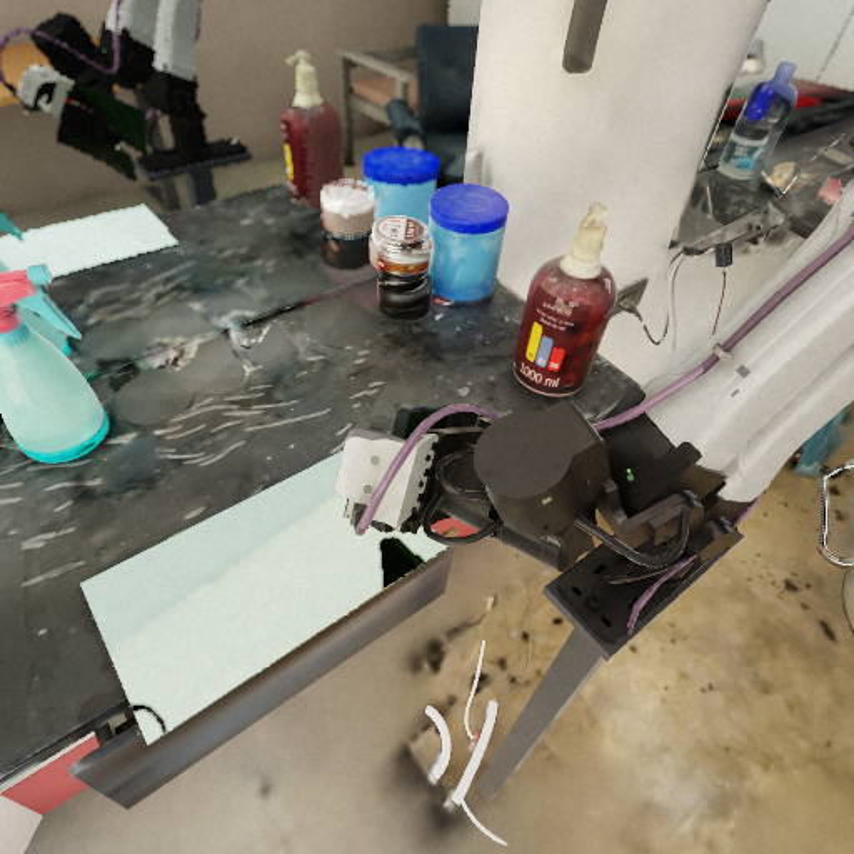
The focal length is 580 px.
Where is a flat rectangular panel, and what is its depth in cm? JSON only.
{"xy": [252, 616], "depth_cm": 50.7}
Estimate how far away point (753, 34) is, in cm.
109.7
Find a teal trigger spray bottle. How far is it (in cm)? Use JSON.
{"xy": [65, 427], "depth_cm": 57.7}
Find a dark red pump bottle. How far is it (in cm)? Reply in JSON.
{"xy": [544, 342], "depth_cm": 67.2}
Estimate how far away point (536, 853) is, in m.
1.24
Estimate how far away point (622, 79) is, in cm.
95.4
